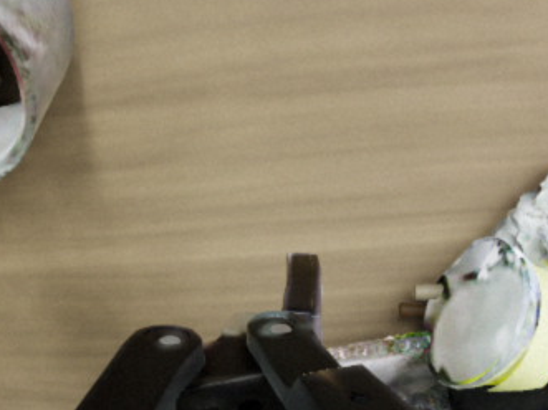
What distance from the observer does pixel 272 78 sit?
9.63 inches

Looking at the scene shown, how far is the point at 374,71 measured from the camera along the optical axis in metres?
0.242

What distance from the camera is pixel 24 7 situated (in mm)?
188

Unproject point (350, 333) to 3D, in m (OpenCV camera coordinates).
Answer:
(0.041, 0.070, 0.347)

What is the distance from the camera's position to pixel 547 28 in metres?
0.228

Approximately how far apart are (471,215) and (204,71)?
0.139 metres

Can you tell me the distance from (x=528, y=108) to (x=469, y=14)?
53 mm

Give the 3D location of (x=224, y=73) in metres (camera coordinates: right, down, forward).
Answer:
(-0.019, -0.050, 0.243)

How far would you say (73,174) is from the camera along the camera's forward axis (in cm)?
27.5

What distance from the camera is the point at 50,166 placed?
271 mm

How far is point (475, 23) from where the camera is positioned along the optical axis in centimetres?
22.8

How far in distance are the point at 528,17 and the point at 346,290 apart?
162mm

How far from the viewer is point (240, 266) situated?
12.29 inches

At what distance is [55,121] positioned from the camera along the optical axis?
0.256 metres

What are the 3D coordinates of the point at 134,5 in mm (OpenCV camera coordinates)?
(-51, -71, 224)
